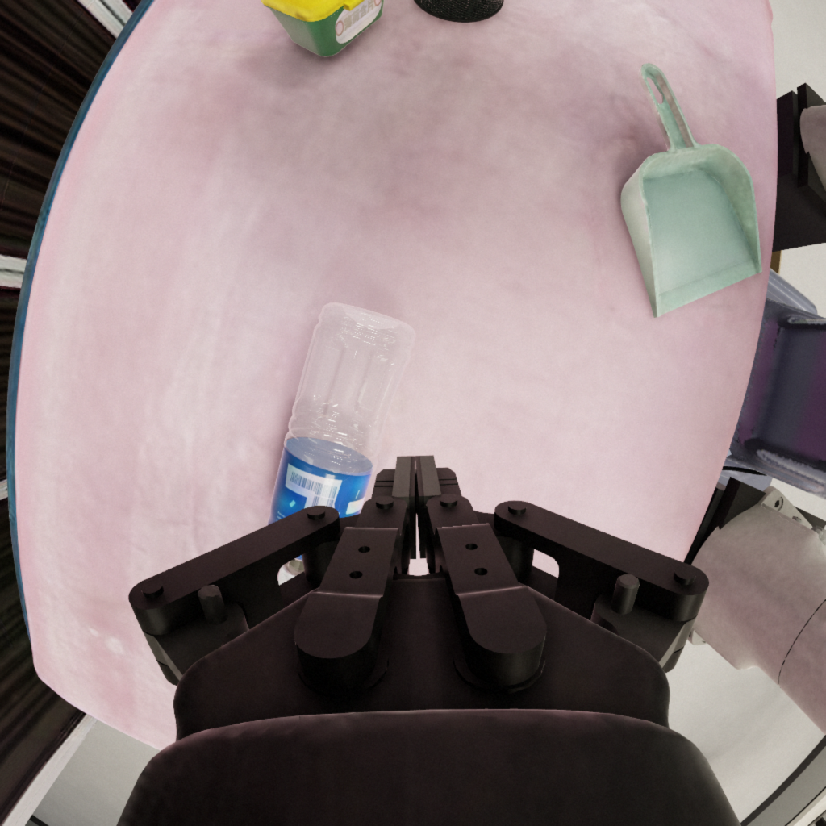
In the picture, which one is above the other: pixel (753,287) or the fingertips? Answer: pixel (753,287)
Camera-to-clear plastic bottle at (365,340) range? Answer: about 24.3 centimeters
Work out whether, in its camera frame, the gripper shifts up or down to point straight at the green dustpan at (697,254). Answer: up
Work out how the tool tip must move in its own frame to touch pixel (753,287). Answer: 32.0 centimeters to the right; 10.3 centimeters up; 17.7 centimeters forward
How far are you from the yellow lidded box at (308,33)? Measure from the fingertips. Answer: about 32.6 centimeters
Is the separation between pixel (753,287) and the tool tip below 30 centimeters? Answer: no
